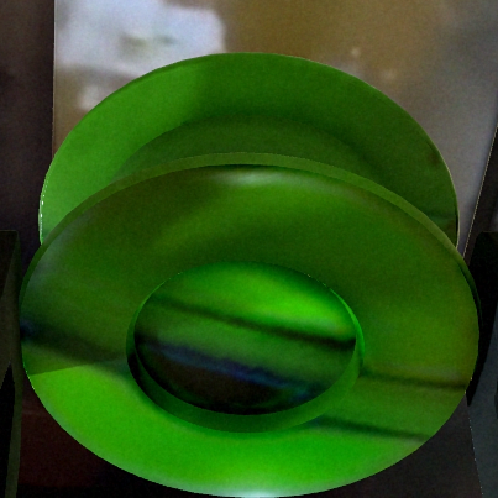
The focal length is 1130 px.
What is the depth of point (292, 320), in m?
0.12
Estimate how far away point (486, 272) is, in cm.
12.1
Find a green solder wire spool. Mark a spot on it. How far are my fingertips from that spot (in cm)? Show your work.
Where the fingertips would meet: pixel (243, 271), depth ≈ 12.8 cm
Green solder wire spool: pixel (274, 360), depth ≈ 12.7 cm
Forward = object depth - fingertip depth = 12.7 - 12.8 = -0.1 cm
Right of the fingertips ≈ 0.3 cm
Down from the fingertips ≈ 1.0 cm
Distance = √(forward² + right² + down²) = √((-0.1)² + 0.3² + 1.0²) = 1.0 cm
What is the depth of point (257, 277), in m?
0.12
